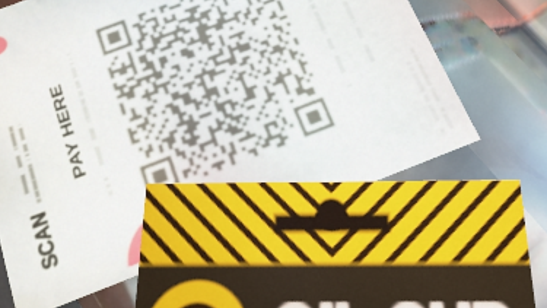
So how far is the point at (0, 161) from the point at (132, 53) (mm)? Around 80 mm
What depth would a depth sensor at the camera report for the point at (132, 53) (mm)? Around 256 mm
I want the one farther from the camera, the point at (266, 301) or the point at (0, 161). The point at (0, 161)
